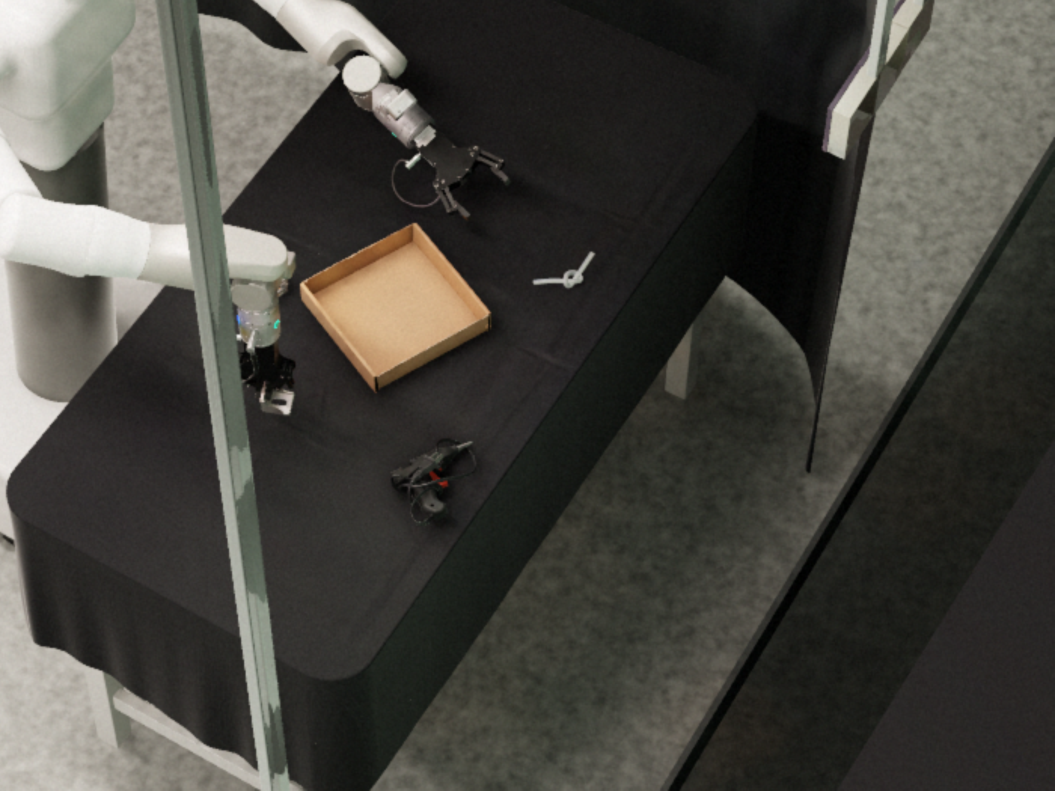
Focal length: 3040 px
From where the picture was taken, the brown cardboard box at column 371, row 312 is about 14.6 ft away.
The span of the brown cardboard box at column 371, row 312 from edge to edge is 0.7 ft.
